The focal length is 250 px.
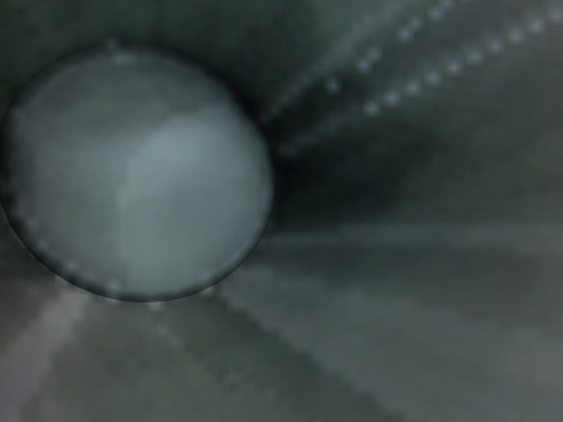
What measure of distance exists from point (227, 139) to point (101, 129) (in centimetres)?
3.6

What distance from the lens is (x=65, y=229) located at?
54 mm

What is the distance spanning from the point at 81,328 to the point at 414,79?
0.070 m

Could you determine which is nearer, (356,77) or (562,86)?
(562,86)

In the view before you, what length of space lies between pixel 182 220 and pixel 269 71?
0.162ft

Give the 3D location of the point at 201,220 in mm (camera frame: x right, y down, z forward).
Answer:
(-25, 3, 74)

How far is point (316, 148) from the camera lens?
7.2 centimetres

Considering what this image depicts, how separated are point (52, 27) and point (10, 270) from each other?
0.167 ft

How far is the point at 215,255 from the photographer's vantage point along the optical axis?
76 millimetres

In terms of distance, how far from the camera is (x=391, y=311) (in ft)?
0.123

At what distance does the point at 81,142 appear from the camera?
0.188ft

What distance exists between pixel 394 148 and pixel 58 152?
77 millimetres

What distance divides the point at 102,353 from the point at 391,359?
35 millimetres

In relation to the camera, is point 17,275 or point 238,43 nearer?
point 17,275

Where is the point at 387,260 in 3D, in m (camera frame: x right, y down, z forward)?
(0.016, 0.008, 0.045)

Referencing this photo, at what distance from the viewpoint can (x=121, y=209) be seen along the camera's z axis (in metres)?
0.061

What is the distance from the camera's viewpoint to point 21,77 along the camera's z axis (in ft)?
0.155

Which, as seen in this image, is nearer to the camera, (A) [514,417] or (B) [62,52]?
(A) [514,417]

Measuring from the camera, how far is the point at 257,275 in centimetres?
6.6

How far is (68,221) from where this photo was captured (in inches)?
2.15

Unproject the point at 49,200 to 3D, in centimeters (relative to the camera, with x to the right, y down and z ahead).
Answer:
(-5.6, -0.3, 5.3)
